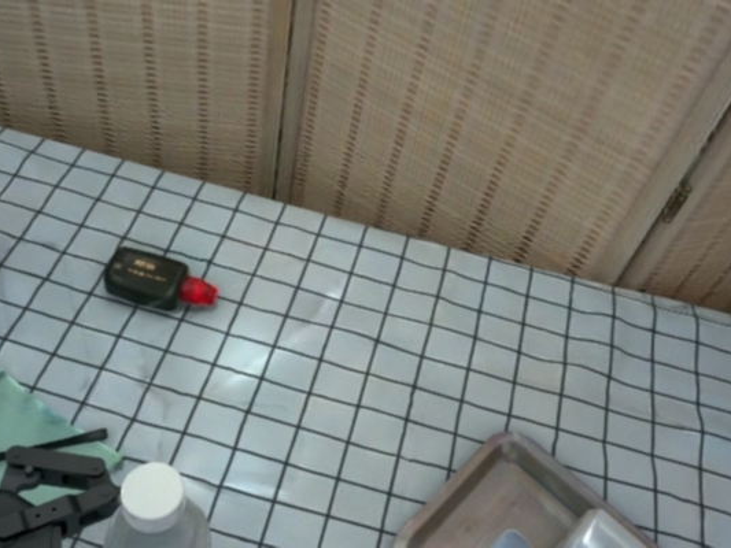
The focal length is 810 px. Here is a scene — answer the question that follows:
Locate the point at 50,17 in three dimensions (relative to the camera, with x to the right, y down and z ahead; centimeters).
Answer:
(-37.5, -30.6, 95.6)

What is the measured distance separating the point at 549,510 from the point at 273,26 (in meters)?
0.631

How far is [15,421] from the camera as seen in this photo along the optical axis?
0.691 meters

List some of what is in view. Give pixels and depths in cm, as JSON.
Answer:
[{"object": "dark small bottle", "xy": [155, 280], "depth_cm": 77.4}]

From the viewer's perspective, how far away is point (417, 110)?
95.1cm

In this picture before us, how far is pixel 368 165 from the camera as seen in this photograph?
1.056 metres

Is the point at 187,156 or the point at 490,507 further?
the point at 187,156

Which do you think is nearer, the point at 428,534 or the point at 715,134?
the point at 428,534

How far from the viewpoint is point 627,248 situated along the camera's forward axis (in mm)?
890

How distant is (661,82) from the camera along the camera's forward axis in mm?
757

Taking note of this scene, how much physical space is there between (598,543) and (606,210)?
38.5 cm

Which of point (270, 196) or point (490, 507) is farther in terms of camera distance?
point (270, 196)

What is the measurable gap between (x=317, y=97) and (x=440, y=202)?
20.7 centimetres

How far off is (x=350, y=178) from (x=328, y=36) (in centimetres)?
20.6

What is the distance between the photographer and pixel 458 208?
3.321 feet

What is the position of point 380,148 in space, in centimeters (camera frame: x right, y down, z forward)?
(1.9, -16.0, 102.5)

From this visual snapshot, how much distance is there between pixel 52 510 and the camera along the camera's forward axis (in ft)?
1.540

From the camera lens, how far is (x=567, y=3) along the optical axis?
76.2 cm
